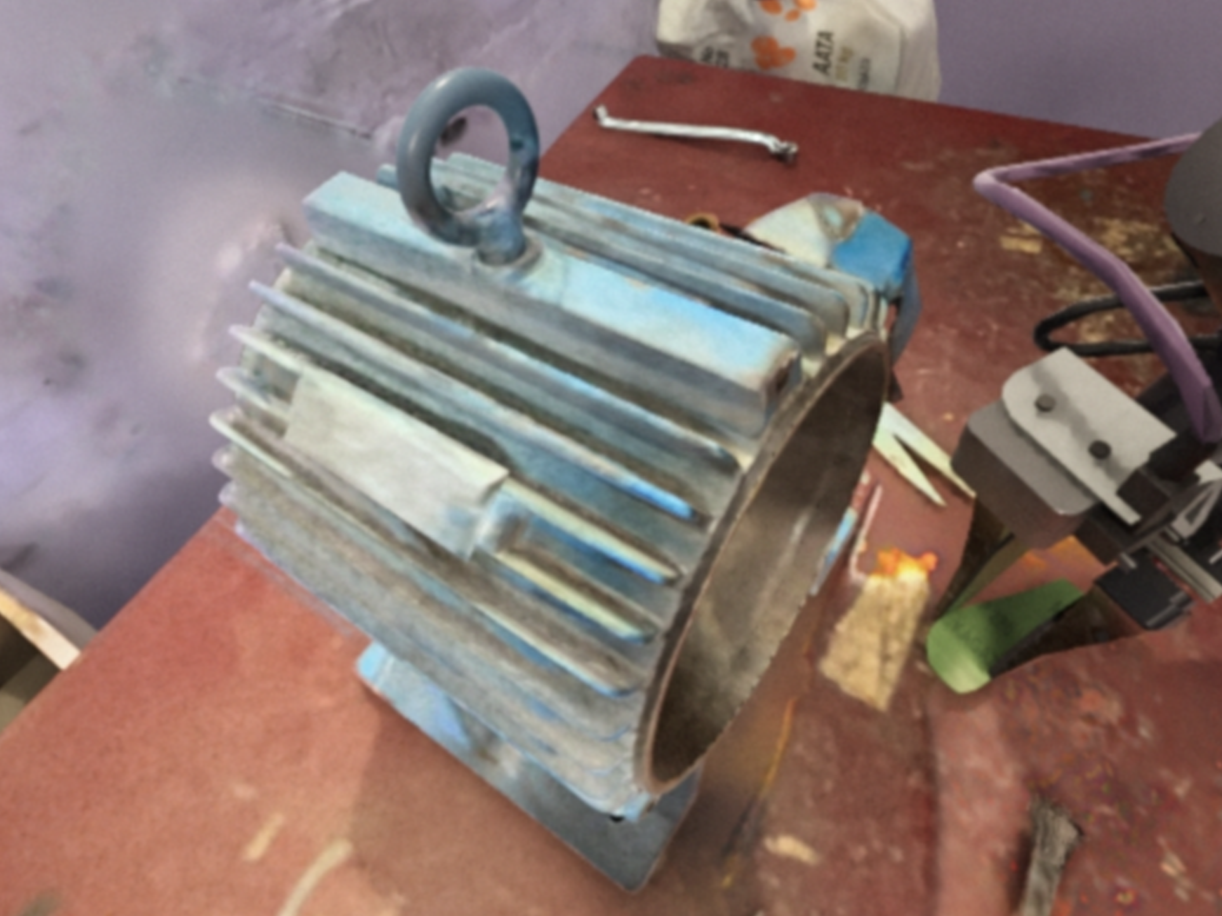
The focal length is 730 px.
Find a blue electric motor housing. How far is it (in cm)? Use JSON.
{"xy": [493, 512], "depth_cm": 18.9}
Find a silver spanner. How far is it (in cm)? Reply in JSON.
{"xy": [787, 154], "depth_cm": 61.2}
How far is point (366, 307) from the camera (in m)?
0.238
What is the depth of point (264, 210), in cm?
85.1
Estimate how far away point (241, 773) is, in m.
0.368
